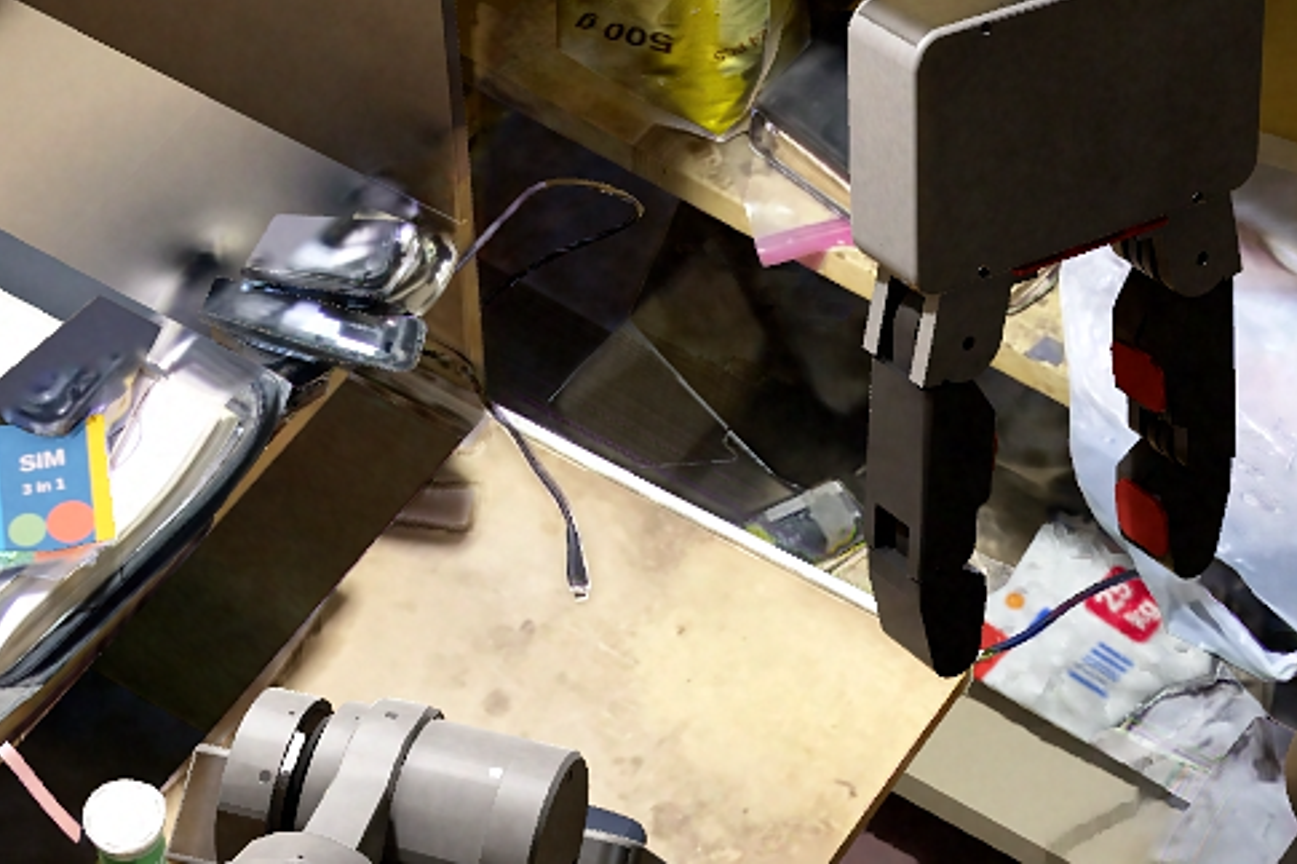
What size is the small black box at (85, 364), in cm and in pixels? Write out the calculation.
Actual span ≈ 7.9 cm
Opposite edges: (13, 425), (144, 316)
Span in the image = √((144 − 13)² + (425 − 316)²) = 170 px
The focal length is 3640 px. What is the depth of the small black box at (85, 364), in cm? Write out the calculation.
Depth = focal length × actual span ÷ span in the image = 3640 × 7.9 ÷ 170 = 169.2 cm
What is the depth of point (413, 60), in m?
1.720
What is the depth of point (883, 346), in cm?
146.9
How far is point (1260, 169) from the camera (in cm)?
203.7
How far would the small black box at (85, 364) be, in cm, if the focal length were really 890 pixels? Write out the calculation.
Depth = focal length × actual span ÷ span in the image = 890 × 7.9 ÷ 170 = 41.4 cm
